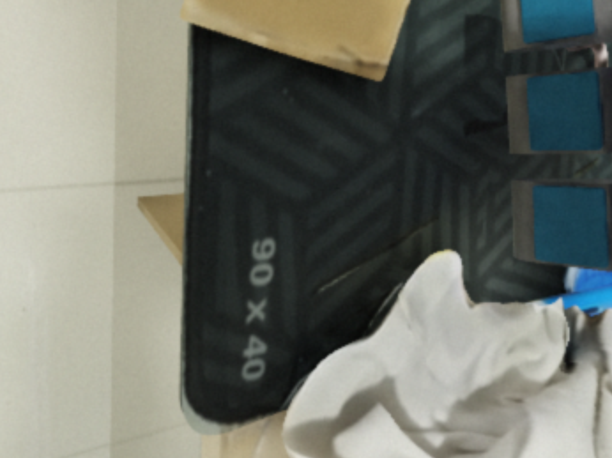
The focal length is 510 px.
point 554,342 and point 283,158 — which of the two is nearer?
point 283,158

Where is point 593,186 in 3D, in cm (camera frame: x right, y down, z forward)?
(8.0, -1.4, 14.7)

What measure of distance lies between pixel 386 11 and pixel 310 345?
0.118 m

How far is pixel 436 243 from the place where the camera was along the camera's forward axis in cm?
21.0

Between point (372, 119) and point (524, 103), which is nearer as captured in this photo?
point (524, 103)

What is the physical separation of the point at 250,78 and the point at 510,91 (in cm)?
8.1

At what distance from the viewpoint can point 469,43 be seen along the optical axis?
0.610 feet

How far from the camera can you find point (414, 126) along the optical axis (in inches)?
7.28

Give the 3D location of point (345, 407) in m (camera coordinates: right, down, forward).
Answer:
(0.013, 0.057, 0.188)

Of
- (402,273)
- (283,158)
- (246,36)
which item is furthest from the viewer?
(402,273)

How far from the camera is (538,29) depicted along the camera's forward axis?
0.468 feet

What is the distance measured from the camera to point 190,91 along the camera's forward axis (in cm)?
13.8

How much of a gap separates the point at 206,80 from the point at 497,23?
0.122m

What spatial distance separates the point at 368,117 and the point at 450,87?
39mm

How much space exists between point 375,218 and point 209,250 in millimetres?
64

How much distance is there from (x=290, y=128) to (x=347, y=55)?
2.9 centimetres

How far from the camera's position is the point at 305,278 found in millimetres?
181

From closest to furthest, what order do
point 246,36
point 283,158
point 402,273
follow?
1. point 246,36
2. point 283,158
3. point 402,273

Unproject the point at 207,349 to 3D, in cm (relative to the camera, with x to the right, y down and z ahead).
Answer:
(-3.2, 3.6, 17.0)

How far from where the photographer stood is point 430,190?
199 millimetres

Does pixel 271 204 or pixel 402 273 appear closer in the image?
pixel 271 204

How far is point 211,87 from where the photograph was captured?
0.141 meters

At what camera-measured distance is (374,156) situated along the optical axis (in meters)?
0.180
